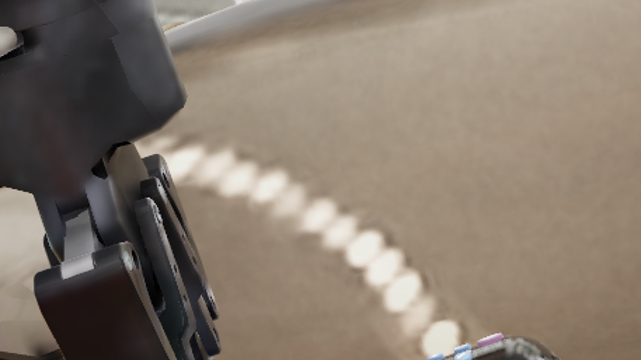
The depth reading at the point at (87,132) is 581 mm.
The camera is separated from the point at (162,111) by 597 mm.
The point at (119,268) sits 554 mm from the camera.
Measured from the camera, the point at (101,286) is 556 mm away.
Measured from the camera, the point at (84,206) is 587 mm away.
